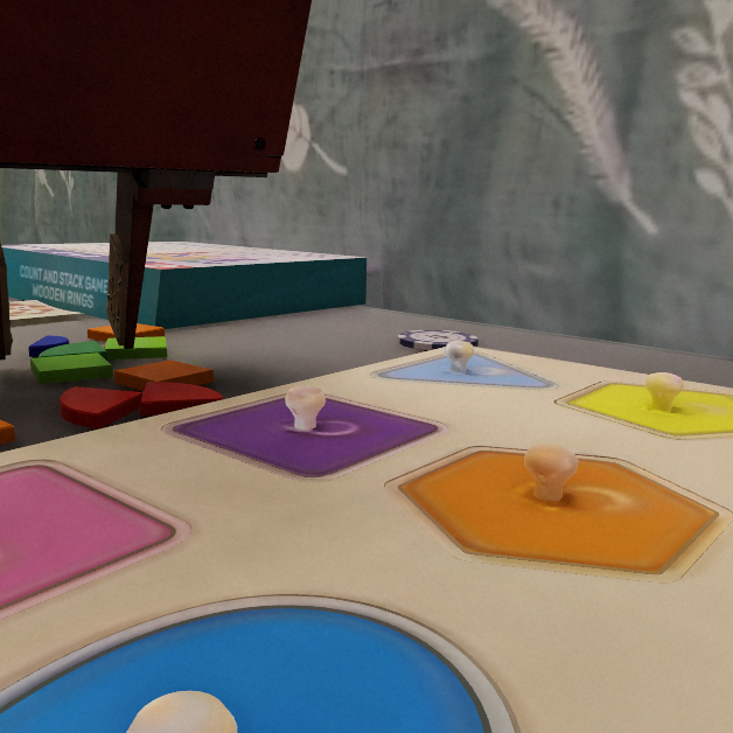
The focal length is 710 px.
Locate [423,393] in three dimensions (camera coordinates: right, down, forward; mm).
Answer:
(19, 9, 234)

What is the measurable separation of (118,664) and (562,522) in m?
0.086

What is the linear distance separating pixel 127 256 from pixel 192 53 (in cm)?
7.9

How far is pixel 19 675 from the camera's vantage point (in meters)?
0.091

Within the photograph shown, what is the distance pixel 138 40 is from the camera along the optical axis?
207mm

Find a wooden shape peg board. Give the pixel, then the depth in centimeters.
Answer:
(665, 716), 8.6 centimeters

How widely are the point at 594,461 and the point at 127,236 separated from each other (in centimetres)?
18.1

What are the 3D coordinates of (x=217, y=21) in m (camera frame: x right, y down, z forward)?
(-0.045, -0.104, 0.215)

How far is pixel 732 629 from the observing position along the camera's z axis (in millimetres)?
105

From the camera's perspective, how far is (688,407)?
0.736ft

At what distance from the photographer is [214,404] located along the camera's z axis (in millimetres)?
216

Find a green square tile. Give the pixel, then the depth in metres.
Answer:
(42,370), 0.258 metres

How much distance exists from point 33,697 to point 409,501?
80 mm

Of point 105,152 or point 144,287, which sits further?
point 144,287

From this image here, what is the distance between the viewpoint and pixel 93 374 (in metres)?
0.266

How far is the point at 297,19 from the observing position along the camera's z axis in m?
0.225

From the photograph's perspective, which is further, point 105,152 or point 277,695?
point 105,152

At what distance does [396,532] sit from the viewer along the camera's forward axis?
0.438 feet

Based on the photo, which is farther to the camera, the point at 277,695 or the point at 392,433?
the point at 392,433
